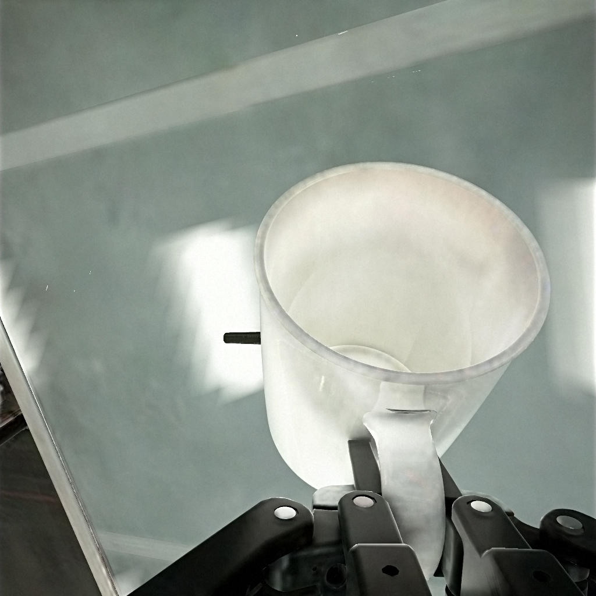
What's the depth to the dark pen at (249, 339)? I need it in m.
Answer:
I'd say 0.351 m.
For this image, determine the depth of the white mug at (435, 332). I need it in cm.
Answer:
The camera is 22.3 cm from the white mug at (435, 332).
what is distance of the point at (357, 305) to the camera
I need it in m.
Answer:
The depth is 0.237 m.
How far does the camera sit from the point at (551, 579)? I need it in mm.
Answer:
About 87 mm from the camera.
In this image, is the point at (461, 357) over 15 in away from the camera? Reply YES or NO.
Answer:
NO
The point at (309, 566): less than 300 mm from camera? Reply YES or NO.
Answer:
YES
